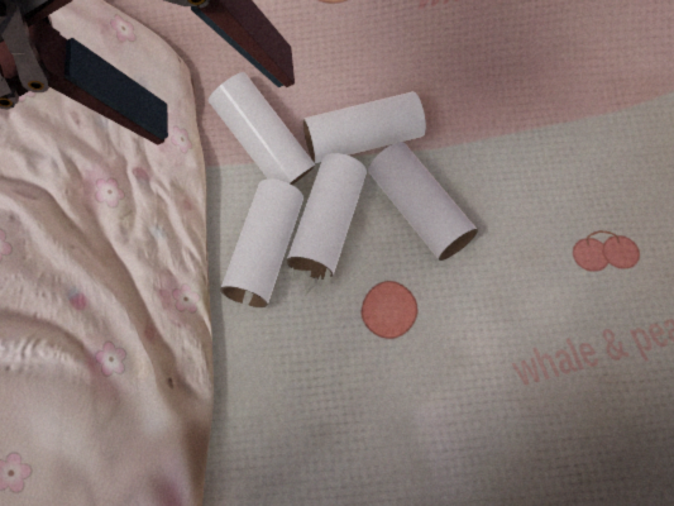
Along the camera's viewing axis, the spot at (192,480) is 52.6 centimetres out.
The camera is separated from the spot at (61,462) by 46.6 centimetres.
The z-distance from the camera to the white paper tube at pixel (401,166) is 62.4 centimetres.
